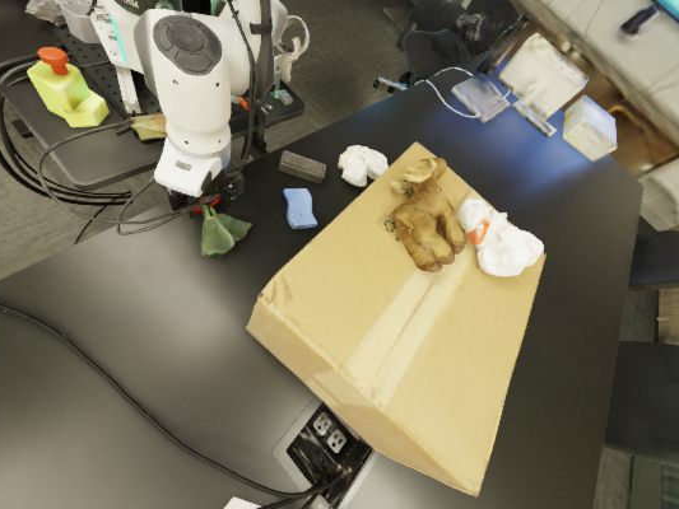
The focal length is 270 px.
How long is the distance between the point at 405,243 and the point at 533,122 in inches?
59.37

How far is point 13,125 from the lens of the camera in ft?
3.788

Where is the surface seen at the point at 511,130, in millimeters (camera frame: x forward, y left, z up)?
(1339, -831, 607)

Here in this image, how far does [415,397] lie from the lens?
33.8 cm

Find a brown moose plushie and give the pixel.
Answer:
[431, 220]

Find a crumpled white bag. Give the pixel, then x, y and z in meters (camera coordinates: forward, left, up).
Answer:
(489, 229), at (0.470, -0.255, 0.043)

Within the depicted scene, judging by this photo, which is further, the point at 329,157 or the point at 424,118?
the point at 424,118

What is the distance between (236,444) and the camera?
469 mm

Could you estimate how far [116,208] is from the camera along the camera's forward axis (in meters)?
1.227

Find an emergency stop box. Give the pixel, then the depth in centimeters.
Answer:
(87, 110), 51.0 centimeters

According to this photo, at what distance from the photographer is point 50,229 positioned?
1100mm

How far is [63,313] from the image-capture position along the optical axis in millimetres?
451

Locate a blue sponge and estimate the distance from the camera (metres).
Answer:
(294, 211), 0.683 metres

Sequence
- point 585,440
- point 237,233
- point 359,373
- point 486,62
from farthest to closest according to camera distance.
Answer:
point 486,62
point 585,440
point 237,233
point 359,373

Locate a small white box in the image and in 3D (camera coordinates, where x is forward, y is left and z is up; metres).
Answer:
[598,140], at (1.443, -1.336, 0.594)

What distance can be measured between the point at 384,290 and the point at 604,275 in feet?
4.042

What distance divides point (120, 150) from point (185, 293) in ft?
1.039

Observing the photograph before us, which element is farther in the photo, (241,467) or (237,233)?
(237,233)

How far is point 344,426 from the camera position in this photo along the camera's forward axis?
0.548 meters

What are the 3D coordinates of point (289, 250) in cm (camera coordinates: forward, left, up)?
(65.5, 12.5, 1.2)

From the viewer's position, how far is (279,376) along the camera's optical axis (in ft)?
1.764

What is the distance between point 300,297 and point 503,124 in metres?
1.478
